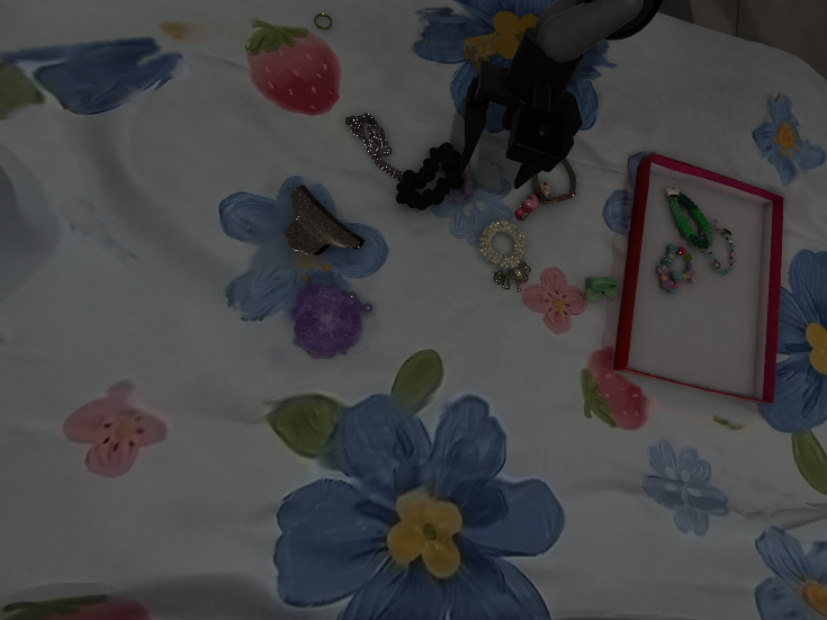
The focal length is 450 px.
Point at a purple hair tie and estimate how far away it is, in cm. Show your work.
Position in the image: (324, 312)
Endpoints: (310, 357), (339, 289)
Size in pixels = √((339 - 310)² + (357 - 289)²) = 74 px
True size ≈ 7.9 cm
Distance = focal length × true size / size in pixels = 450 × 7.9 / 74 = 48.0 cm
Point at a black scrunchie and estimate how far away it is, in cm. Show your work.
Position in the image: (411, 196)
Endpoints: (404, 203), (460, 156)
Size in pixels = √((460 - 404)² + (203 - 156)²) = 73 px
True size ≈ 8.8 cm
Distance = focal length × true size / size in pixels = 450 × 8.8 / 73 = 54.2 cm
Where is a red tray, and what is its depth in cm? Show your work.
Position in the image: (712, 321)
Endpoints: (692, 388), (718, 173)
Size in pixels = √((718 - 692)² + (388 - 173)²) = 217 px
True size ≈ 29.6 cm
Distance = focal length × true size / size in pixels = 450 × 29.6 / 217 = 61.4 cm
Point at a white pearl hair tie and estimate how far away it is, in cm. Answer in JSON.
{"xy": [495, 227], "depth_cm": 55.2}
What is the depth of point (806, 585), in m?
0.50
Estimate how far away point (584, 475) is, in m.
0.51
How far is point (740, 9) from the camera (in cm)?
131.0
